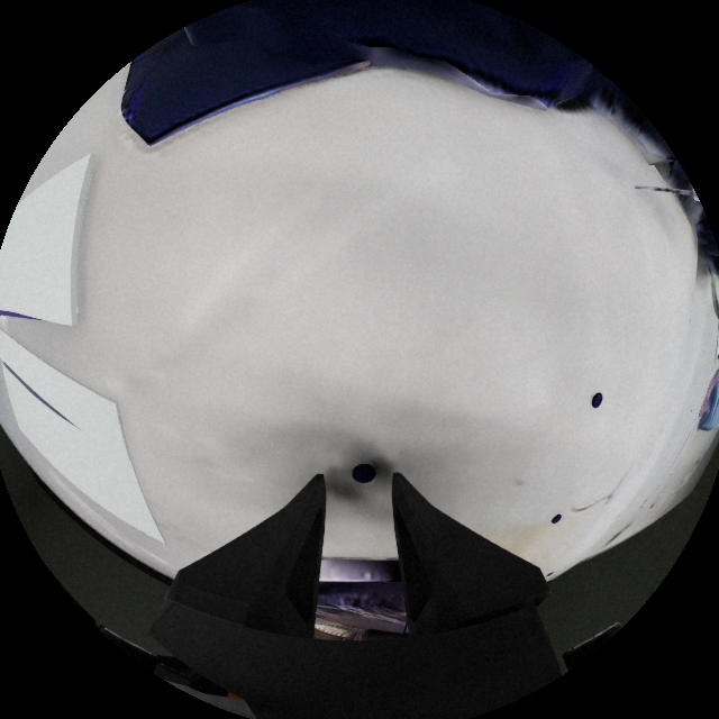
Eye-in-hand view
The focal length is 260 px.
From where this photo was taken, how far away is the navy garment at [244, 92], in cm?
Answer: Roughly 5.6 cm
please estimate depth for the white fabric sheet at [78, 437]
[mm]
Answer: Roughly 103 mm
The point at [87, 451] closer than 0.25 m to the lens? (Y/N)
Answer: Y
